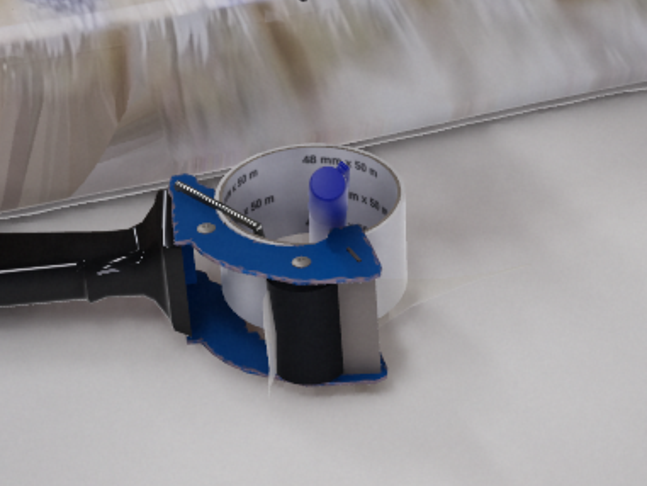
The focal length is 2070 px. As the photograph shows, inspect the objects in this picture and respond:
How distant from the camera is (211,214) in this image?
36.21 inches

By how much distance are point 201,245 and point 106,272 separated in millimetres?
54

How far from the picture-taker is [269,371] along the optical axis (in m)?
0.906

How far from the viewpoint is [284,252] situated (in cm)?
88.9

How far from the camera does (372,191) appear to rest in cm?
95.9

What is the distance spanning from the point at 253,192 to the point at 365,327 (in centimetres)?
10.8

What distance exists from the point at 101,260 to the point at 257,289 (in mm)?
73

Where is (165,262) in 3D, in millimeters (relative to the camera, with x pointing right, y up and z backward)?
(-70, -9, -912)

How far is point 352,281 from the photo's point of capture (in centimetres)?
86.8

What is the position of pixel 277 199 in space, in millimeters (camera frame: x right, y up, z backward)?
(-22, 20, -972)

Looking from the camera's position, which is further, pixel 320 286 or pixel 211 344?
pixel 211 344

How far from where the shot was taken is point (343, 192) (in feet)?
2.830

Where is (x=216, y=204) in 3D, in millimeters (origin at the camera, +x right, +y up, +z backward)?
(-48, 17, -920)

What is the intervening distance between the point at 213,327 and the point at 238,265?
64mm

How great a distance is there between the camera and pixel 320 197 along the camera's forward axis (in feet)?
2.825

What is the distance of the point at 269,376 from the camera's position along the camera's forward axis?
0.904m

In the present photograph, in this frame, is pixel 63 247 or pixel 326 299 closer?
pixel 326 299

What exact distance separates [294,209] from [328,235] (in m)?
0.082

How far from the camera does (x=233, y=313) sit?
3.106ft

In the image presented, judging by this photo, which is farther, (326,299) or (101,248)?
(101,248)
